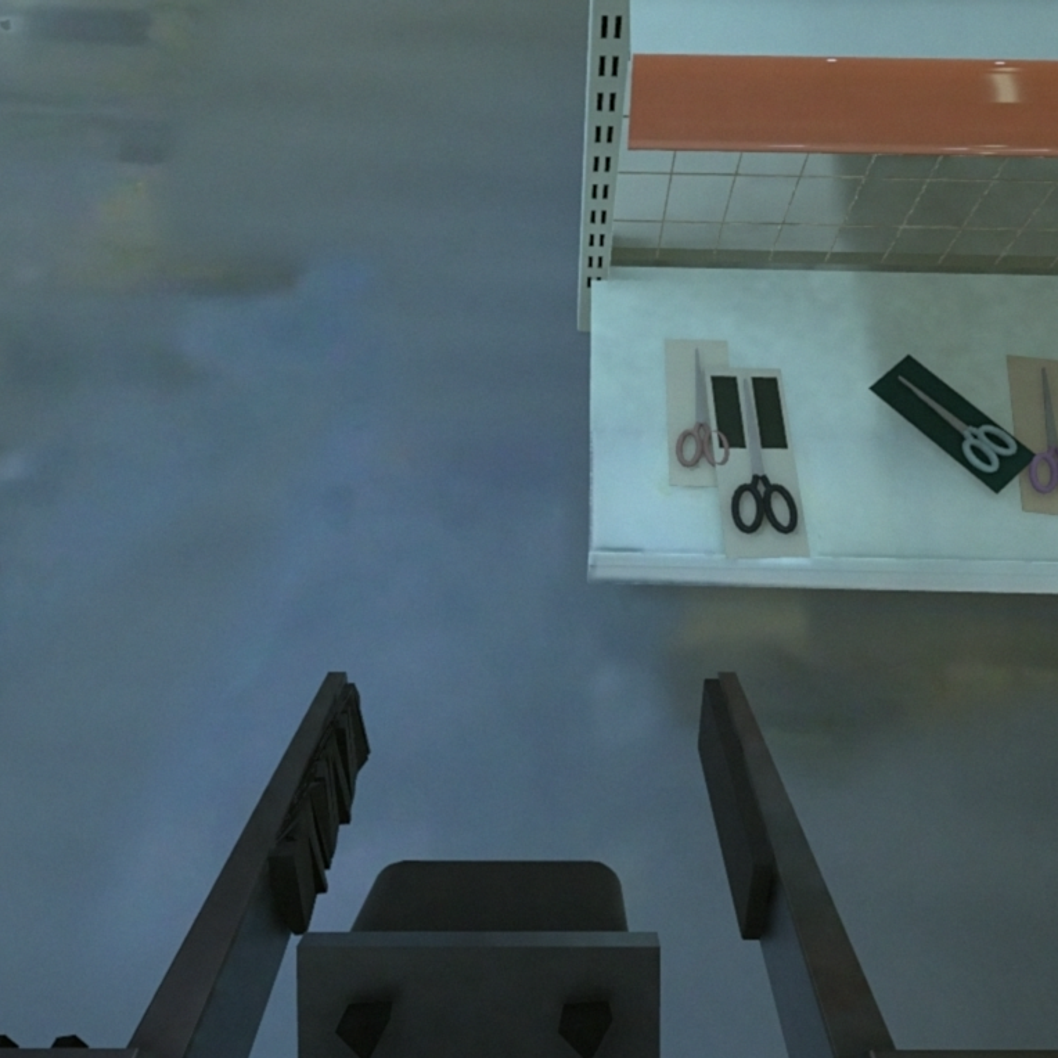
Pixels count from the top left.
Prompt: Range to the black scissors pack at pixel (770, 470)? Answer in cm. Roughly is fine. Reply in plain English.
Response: Close to 78 cm.

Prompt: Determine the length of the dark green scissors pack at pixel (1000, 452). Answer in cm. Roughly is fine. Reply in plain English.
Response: Around 16 cm, longest side.

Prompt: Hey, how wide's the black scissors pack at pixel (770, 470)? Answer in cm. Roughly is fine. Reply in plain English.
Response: The black scissors pack at pixel (770, 470): about 8 cm.

